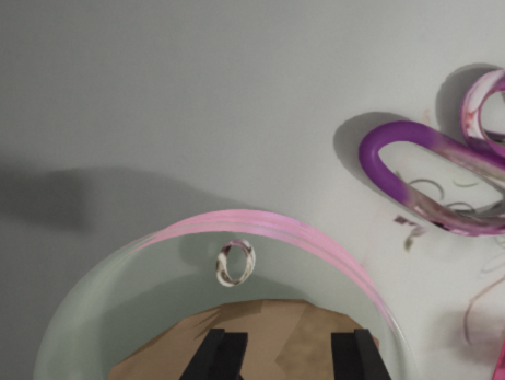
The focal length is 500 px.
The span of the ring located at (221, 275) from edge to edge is 1.8 cm.
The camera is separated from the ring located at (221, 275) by 23.1 cm.
